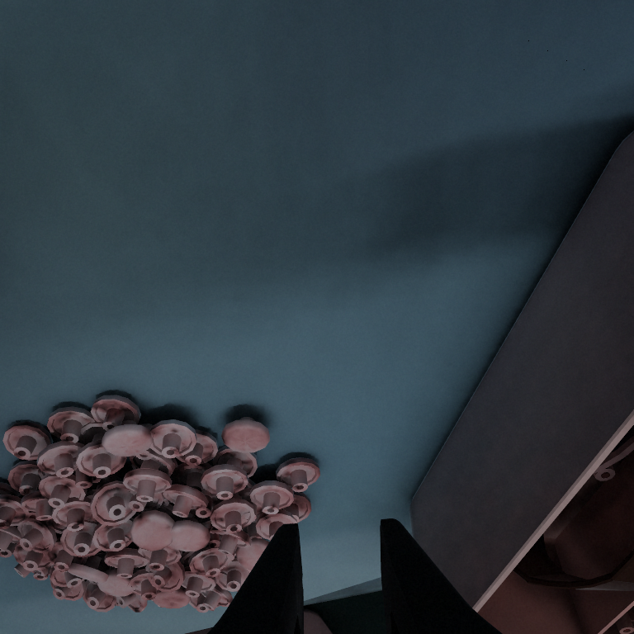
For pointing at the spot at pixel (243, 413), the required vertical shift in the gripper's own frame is down.
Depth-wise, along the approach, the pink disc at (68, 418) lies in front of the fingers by 0.090 m.
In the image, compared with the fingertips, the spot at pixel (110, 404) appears higher.
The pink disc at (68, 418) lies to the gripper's left.
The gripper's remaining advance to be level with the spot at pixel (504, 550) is 0.037 m.
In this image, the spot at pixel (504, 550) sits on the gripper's right.
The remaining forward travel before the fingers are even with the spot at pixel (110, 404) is 0.089 m.
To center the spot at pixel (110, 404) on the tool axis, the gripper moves 0.070 m left and 0.022 m down.
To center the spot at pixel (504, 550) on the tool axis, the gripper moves 0.044 m right and 0.036 m down.
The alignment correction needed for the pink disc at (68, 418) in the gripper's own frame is 0.086 m left and 0.028 m down.
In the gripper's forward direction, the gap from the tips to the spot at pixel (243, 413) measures 0.094 m.
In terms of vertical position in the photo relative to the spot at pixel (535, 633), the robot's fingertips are further up.
